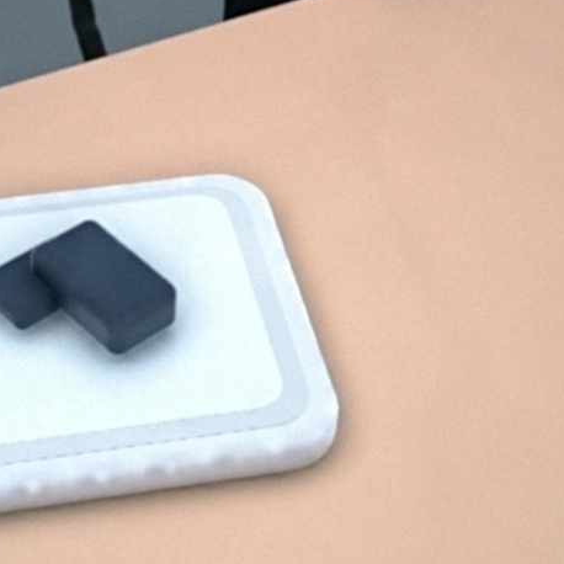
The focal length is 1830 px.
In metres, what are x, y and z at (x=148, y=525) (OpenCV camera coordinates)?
(-0.026, 0.048, 0.361)

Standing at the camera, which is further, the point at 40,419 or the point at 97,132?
the point at 97,132

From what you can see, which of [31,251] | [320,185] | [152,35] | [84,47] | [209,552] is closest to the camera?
[209,552]

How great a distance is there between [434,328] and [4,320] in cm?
9.4

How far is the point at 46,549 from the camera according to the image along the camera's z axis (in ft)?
1.166

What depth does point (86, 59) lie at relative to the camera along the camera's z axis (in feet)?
1.853

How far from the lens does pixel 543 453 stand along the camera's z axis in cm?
38.1

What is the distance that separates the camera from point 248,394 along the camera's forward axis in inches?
14.73

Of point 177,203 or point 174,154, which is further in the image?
point 174,154

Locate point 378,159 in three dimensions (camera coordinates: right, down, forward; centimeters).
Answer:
(2.3, -3.0, 44.5)

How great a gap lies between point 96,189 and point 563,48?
138 mm

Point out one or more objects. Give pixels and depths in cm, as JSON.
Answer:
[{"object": "dark navy rectangular block", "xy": [115, 318], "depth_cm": 37.0}]

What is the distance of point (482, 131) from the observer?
45.5 cm

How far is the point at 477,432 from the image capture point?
0.384m

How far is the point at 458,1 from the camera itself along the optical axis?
49.4cm

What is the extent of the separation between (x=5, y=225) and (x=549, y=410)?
126 millimetres

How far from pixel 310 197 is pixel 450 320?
4.9 centimetres

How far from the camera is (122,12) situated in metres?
1.890
